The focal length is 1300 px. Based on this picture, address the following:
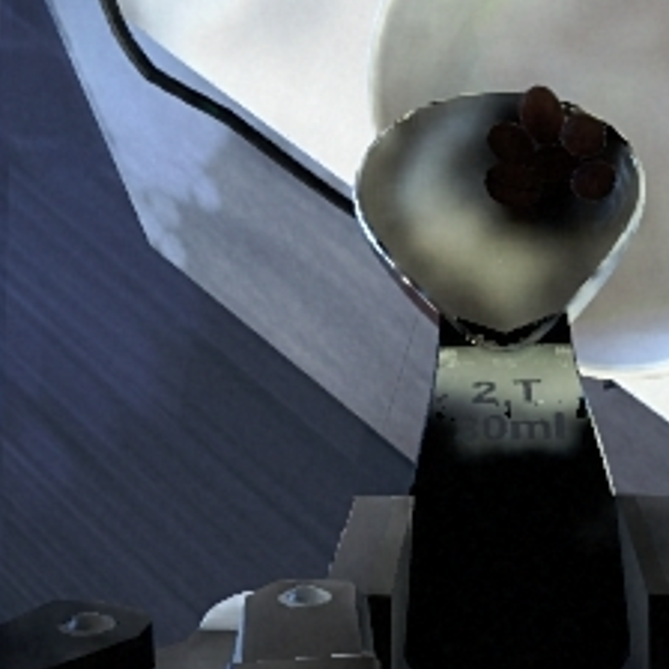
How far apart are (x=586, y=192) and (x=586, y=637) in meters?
0.09

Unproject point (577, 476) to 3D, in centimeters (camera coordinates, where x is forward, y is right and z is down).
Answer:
(16.6, 3.1, 1.8)

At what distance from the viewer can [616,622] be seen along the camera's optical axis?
5.94 inches

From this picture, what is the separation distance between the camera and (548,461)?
16.8cm

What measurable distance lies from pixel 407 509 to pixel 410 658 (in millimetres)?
18

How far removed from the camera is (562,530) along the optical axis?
6.34 inches

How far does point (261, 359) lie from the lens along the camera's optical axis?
2.07 metres

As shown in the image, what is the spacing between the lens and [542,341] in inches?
7.43

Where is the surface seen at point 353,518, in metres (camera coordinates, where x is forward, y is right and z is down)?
(0.157, 0.002, 0.022)

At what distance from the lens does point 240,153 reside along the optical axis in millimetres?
1885

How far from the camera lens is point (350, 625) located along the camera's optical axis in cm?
11.7

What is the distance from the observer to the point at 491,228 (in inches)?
8.97

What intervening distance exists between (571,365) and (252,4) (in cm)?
28.1
